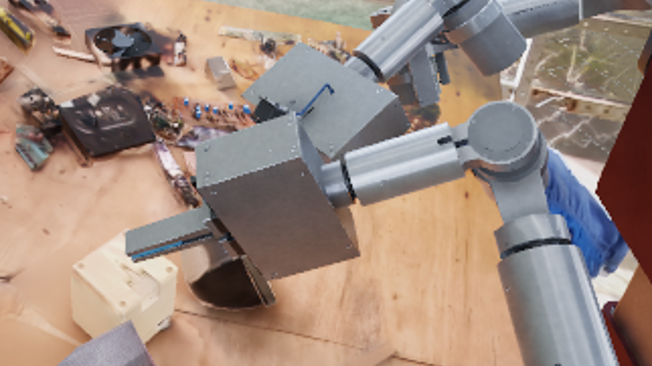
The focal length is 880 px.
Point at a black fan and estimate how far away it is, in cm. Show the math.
Location: (136, 47)
Endpoints: (89, 52), (155, 42)
Size in the image = √((155 − 89)² + (52 − 42)²) = 67 px
Real size ≈ 11.9 cm
Distance from the camera = focal length × real size ÷ size in the image = 880 × 11.9 ÷ 67 = 156.3 cm
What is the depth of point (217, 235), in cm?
70.0
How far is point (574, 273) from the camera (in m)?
0.604
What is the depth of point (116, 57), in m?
1.509
